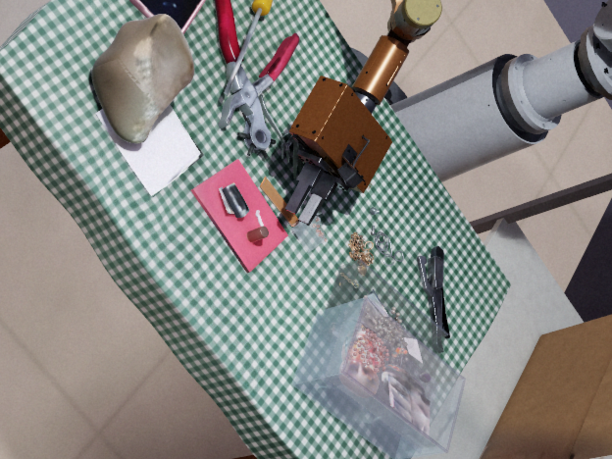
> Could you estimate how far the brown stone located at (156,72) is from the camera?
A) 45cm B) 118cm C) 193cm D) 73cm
B
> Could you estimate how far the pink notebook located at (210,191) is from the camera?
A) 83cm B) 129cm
B
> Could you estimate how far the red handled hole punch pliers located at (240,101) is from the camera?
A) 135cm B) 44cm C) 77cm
A
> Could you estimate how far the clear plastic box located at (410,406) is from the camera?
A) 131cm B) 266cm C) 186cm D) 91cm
A
